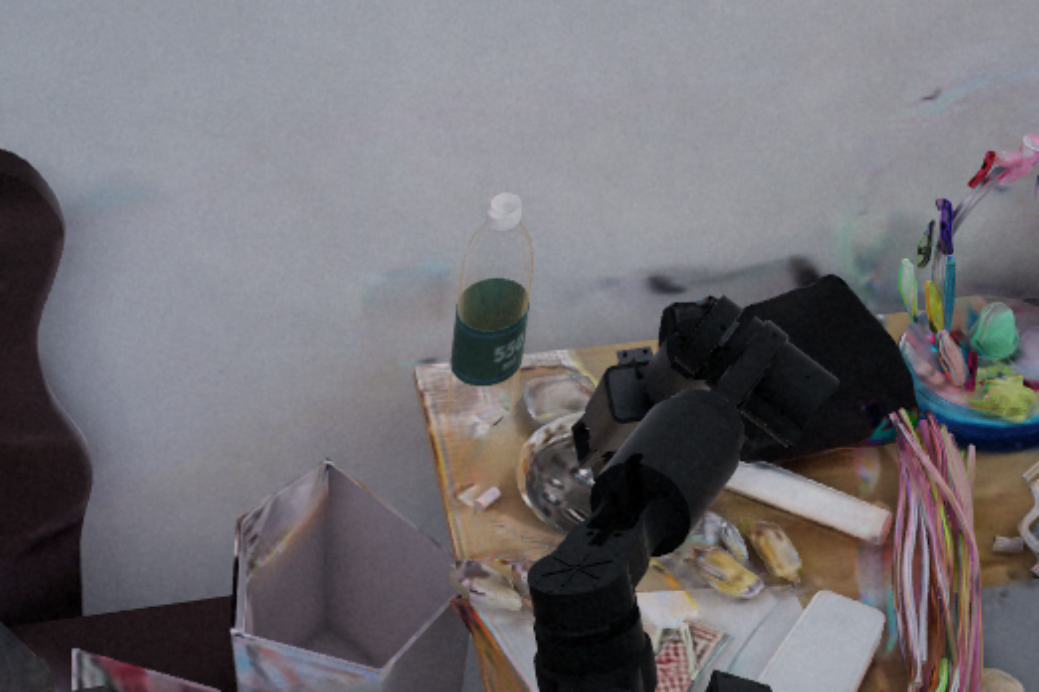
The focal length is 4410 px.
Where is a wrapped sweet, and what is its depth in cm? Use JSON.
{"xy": [723, 563], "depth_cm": 339.4}
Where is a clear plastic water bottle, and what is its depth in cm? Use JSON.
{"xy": [490, 345], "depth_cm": 344.7}
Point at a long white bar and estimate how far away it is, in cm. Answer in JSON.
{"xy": [823, 506], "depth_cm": 344.3}
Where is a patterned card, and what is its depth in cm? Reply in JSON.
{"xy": [711, 645], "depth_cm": 334.3}
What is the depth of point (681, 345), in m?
3.090
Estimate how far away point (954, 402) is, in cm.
352.8
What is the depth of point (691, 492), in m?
2.903
